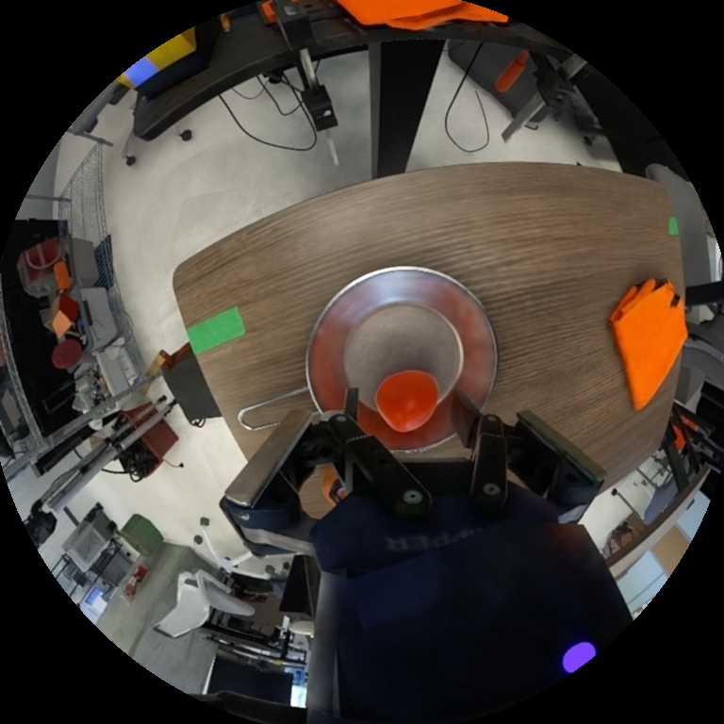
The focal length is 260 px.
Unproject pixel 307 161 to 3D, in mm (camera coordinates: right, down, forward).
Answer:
(-194, -716, 718)

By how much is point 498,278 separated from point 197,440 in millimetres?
1391

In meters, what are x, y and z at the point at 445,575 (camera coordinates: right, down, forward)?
(0.013, 0.033, 0.029)

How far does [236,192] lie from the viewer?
29.66 inches

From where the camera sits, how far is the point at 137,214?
0.754 meters

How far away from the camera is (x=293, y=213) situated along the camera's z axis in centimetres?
16.4

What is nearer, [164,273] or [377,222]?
[377,222]

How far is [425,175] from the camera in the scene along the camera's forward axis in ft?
0.498

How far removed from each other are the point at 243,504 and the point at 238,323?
0.161 metres

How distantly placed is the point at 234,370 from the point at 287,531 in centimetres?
16.7

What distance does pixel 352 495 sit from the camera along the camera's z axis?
0.076 m

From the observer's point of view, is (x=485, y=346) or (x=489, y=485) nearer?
(x=489, y=485)

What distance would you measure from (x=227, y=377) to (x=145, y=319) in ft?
3.819

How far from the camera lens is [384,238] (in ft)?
0.552

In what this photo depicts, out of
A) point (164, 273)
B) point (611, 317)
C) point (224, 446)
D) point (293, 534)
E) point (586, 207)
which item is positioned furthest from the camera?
point (224, 446)

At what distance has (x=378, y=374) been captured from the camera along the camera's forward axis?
0.196 meters

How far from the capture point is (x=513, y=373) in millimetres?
195
